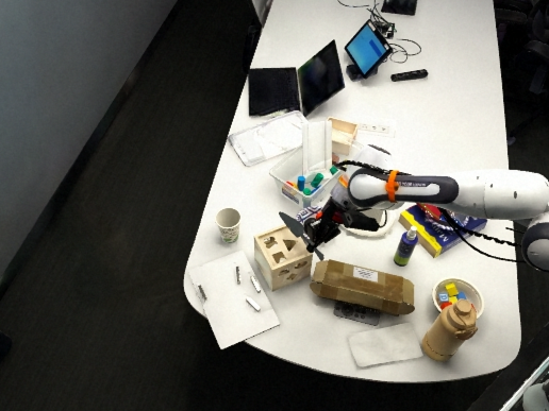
- The white napkin at (376, 344) and the white plastic bin lid at (260, 142): which one is nearer to the camera?
= white napkin
- Tell me if the laptop at (268, 97) is farther away than the white board at (226, 326).
= yep
- distance camera the tablet at (366, 49)
I need it in m.
= 2.14
- closest to cam between the surface at (195, 286) and the surface at (201, 344)?
= surface at (195, 286)
- does the surface at (414, 192) sit closer to the lens than the surface at (301, 388) does
= yep
- what depth is the surface at (71, 349) at
I need it in m.
= 2.18
- So how far away from us is the surface at (247, 150) in this picture, in m?
= 1.91
- Where along the depth axis is the surface at (323, 76), counting from the camera, in m?
= 2.05
